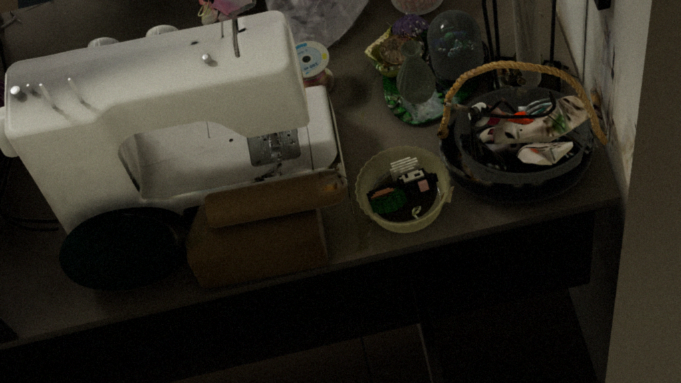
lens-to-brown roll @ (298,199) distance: 159 centimeters.
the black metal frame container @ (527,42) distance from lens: 164 centimeters.
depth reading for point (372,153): 175 centimeters.
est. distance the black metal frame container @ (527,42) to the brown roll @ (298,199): 37 centimeters.
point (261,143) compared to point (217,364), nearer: Point (261,143).
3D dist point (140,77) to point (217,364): 63 centimeters.
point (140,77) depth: 151 centimeters.
